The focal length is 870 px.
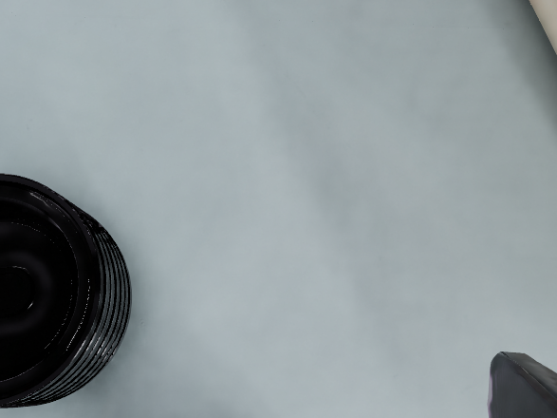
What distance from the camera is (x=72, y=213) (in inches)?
13.26

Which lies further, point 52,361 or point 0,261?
point 0,261

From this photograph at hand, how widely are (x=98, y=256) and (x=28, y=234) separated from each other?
37 mm

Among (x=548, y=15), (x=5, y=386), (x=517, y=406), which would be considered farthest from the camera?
(x=548, y=15)

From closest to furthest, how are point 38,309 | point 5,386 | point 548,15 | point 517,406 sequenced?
point 517,406 < point 5,386 < point 38,309 < point 548,15

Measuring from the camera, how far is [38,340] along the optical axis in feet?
1.123

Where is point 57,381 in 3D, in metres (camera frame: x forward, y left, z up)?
(0.330, 0.084, -0.066)

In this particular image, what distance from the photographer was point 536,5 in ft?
1.274

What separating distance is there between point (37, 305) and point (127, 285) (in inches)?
1.68

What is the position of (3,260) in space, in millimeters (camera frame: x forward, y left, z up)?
(351, 112, -21)

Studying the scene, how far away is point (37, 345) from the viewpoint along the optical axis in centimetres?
34.2

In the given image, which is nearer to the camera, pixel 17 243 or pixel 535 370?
pixel 535 370

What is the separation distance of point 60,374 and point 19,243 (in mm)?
59

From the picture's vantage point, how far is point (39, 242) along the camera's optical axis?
13.82 inches

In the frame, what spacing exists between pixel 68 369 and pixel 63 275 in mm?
39

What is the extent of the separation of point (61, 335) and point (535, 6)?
0.823ft

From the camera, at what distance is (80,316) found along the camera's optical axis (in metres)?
0.327

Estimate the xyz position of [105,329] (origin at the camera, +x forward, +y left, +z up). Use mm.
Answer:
(345, 69, -48)

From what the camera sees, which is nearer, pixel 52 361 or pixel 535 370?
pixel 535 370

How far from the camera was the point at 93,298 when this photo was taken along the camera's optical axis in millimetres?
333

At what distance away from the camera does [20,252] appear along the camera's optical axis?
13.79 inches

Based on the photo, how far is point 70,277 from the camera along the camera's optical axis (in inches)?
13.67

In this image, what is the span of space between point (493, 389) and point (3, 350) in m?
0.245
